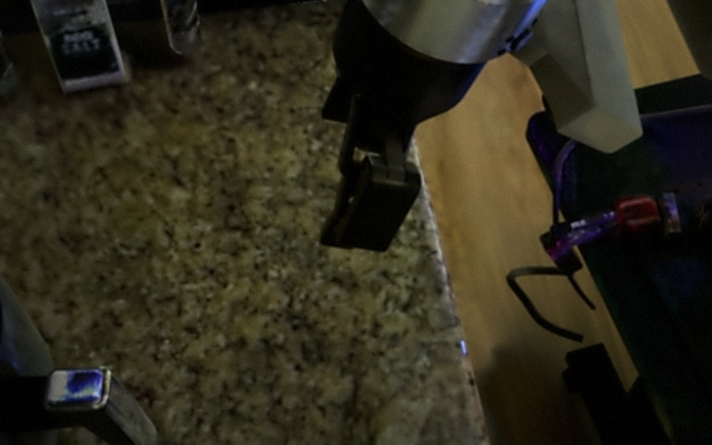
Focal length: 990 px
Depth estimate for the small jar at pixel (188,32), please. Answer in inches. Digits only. 38.3
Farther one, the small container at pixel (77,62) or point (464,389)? small container at pixel (77,62)
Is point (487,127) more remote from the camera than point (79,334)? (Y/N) Y
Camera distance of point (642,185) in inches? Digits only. 43.1
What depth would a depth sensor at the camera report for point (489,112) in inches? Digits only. 83.5
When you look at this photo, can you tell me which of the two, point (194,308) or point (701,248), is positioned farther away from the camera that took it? point (701,248)
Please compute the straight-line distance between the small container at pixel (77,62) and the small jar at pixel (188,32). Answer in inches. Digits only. 4.4
